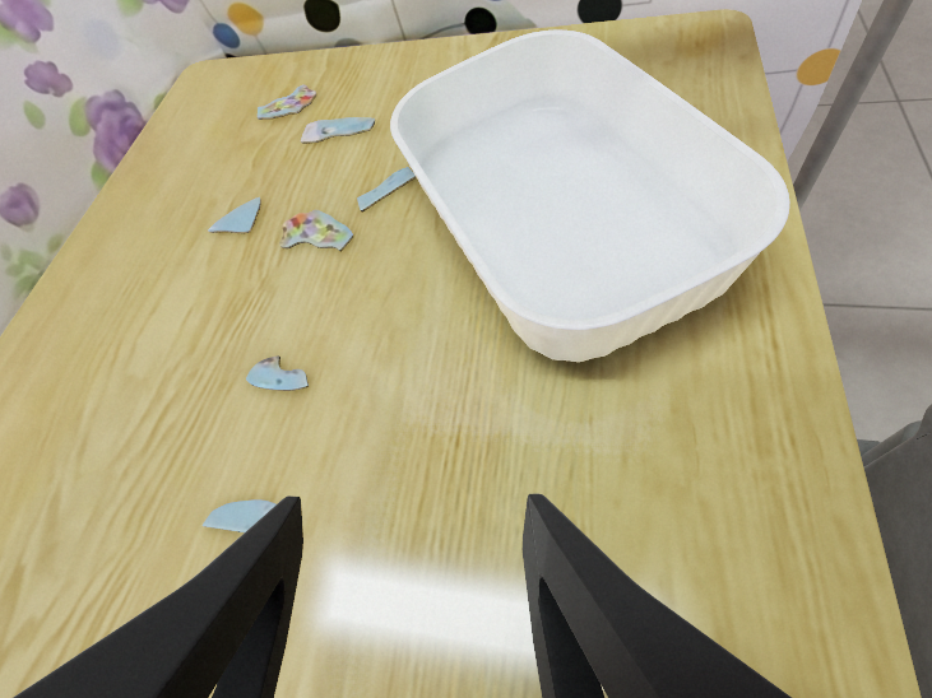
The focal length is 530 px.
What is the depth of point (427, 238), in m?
0.406
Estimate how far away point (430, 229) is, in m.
0.410
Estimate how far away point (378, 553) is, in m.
0.287
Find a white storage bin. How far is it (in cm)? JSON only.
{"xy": [566, 129], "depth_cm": 43.0}
